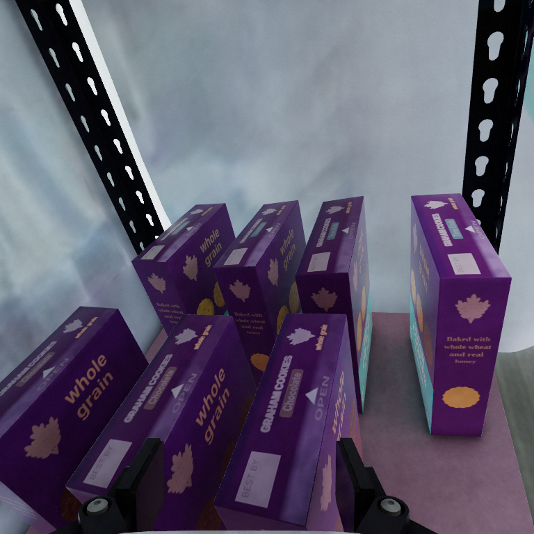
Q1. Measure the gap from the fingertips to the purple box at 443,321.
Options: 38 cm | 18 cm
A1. 18 cm

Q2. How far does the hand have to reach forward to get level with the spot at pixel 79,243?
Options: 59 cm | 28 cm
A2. 28 cm

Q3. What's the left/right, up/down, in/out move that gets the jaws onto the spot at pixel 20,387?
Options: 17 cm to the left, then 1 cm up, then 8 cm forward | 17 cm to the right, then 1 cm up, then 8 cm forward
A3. 17 cm to the left, then 1 cm up, then 8 cm forward

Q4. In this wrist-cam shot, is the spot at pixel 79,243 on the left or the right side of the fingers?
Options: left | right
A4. left

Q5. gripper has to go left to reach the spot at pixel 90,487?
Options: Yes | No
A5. Yes

